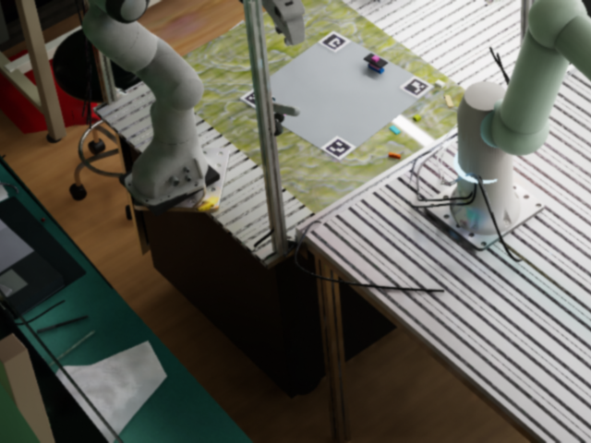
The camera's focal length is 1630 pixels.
Am I right that the point at 259,365 is closer to the camera than the point at 319,248, or not? -> no
How far is the point at 304,113 located from the point at 560,224? No need to be exact. -> 0.8 m
Report the depth value at the point at 432,314. No need to be exact. -> 3.8 m
